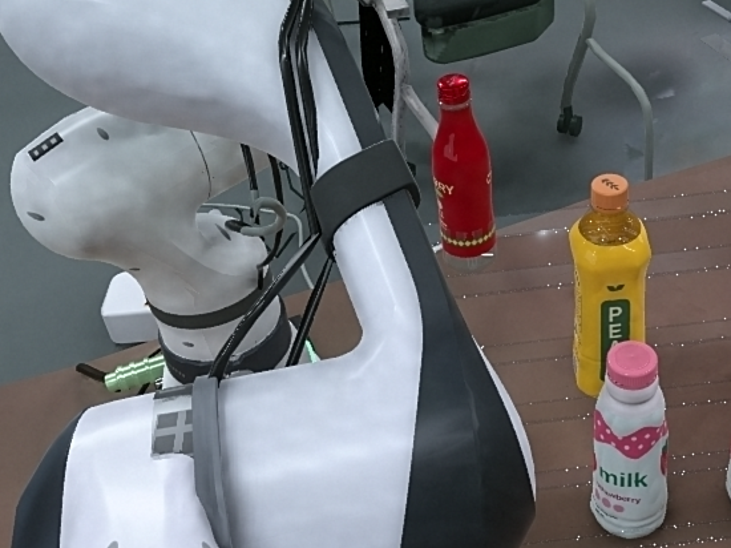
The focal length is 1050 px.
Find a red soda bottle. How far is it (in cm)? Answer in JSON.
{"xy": [461, 245], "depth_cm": 93.2}
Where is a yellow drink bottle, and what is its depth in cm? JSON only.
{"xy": [617, 278], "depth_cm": 85.2}
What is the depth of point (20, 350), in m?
2.254
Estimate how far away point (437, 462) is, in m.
0.360
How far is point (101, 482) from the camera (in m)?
0.348
